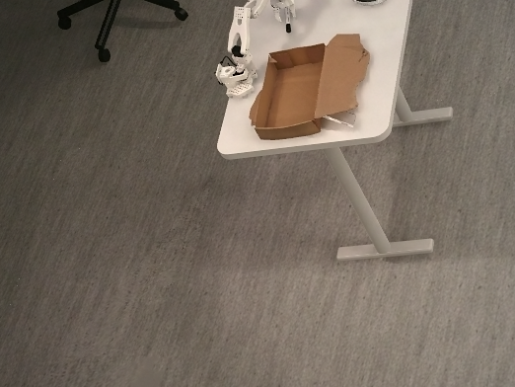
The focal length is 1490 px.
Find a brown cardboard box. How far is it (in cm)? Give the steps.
Position in the image: (297, 101)
Opposite edges: (255, 97), (364, 76)
Apparent size = sqrt((364 - 255)**2 + (97 - 76)**2) = 111 px
Actual size ~ 33.5 cm
Depth = focal length * actual size / apparent size = 1490 * 33.5 / 111 = 449.7 cm
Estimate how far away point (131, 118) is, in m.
5.926
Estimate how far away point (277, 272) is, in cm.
512.4
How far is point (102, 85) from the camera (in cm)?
613.0
